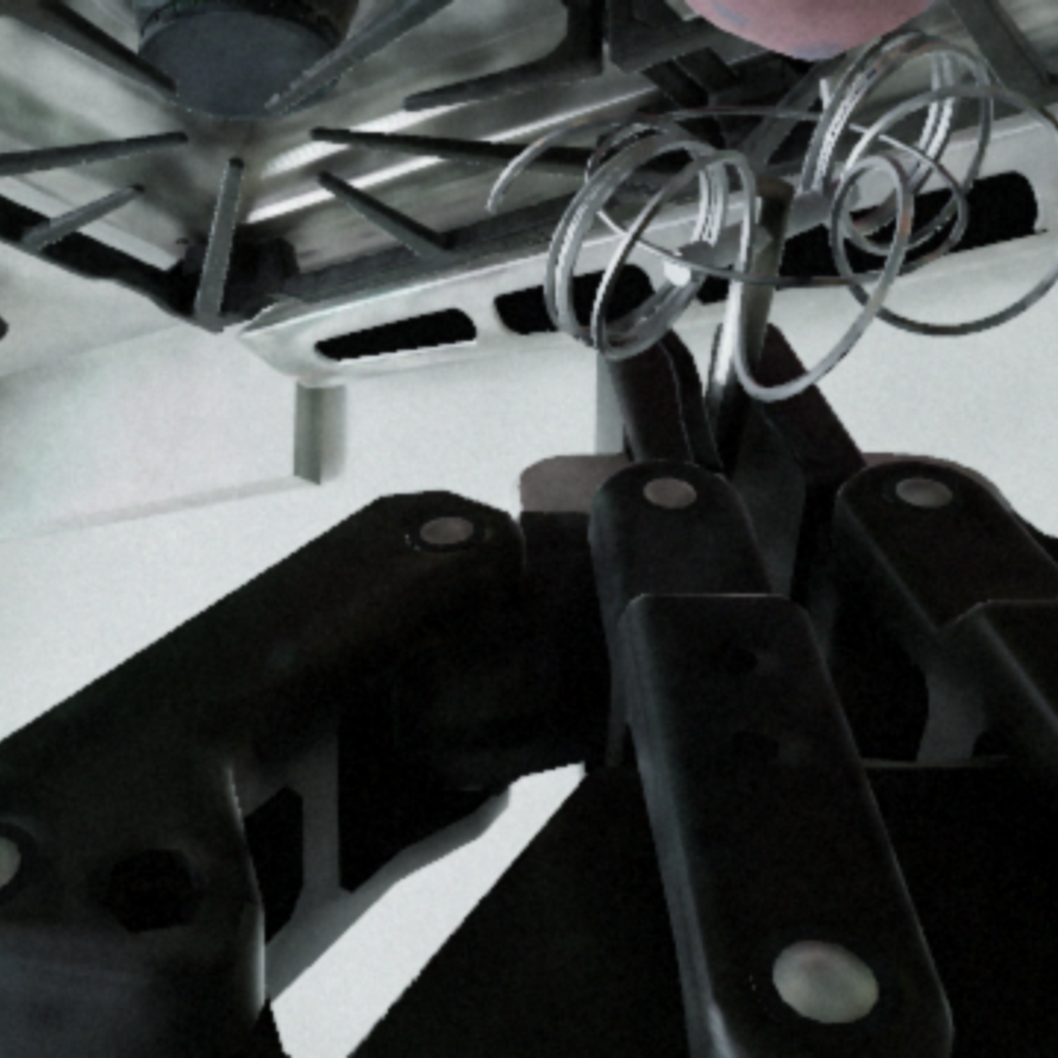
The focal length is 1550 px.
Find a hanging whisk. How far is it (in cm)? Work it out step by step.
Location: (821, 201)
Opposite edges: (580, 343), (1011, 91)
Span in pixels = √((1011 − 580)² + (343 − 91)²) = 499 px
Real span ≈ 4.1 cm
Distance from the camera = focal length × real span / span in pixels = 1550 × 4.1 / 499 = 12.7 cm
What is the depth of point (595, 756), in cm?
12.8
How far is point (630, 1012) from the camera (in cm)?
8.0
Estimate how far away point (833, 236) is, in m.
0.13
